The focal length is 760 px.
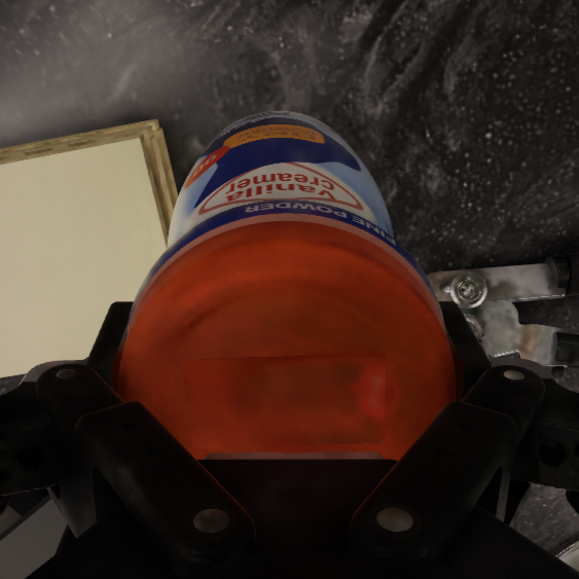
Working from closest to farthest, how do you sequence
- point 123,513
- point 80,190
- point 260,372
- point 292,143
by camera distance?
point 123,513 < point 260,372 < point 292,143 < point 80,190

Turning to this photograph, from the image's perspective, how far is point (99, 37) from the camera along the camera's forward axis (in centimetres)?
39.0

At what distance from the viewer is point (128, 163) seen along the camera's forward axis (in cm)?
35.8

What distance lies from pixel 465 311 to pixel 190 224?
260 mm

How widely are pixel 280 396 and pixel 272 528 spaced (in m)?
0.052

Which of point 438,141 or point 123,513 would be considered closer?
point 123,513

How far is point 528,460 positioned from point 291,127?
0.144 m

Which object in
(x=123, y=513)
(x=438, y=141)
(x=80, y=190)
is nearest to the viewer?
(x=123, y=513)

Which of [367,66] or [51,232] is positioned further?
[367,66]

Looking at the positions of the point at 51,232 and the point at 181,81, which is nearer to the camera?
the point at 51,232

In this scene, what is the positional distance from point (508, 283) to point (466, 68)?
120 millimetres

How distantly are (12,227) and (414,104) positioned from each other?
0.218m

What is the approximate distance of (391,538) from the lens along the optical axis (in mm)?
100

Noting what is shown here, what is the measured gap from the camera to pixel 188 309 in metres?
0.152

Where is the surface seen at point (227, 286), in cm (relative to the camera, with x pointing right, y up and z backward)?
(-1.2, 0.1, -15.1)

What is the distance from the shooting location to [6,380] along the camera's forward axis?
46.5 centimetres

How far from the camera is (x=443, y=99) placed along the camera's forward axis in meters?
0.405

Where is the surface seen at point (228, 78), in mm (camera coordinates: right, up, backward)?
(-32, 112, -399)

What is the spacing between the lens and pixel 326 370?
16.0 centimetres

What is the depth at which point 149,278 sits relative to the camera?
0.169 m

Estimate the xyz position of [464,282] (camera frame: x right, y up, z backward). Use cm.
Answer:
(9.5, 0.4, -41.6)

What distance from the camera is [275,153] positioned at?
0.735ft

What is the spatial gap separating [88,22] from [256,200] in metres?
0.250
